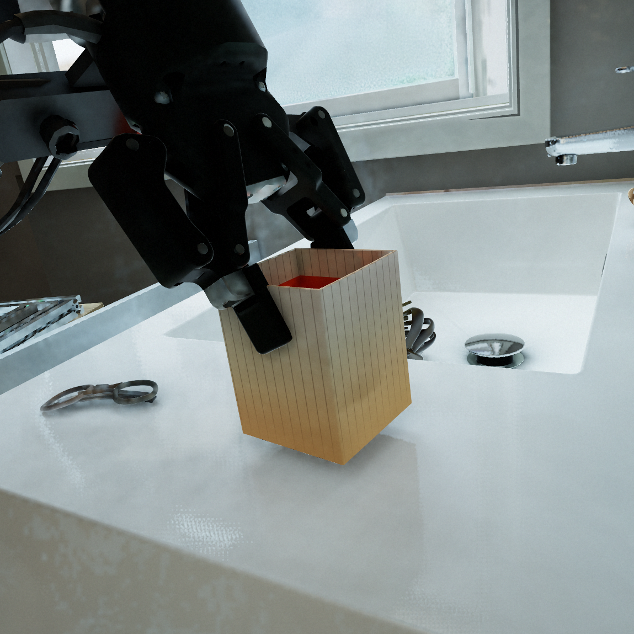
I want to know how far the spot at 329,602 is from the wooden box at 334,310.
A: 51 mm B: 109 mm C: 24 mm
B

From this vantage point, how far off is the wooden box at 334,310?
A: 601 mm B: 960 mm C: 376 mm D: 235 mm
D

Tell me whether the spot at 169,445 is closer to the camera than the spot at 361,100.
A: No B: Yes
B

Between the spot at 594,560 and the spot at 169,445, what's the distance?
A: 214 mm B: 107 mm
A

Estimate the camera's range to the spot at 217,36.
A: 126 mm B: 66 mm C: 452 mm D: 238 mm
D

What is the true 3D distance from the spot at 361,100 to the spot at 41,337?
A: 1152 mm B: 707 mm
B

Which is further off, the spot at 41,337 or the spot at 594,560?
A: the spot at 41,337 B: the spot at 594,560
A

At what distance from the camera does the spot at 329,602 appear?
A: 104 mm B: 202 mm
B

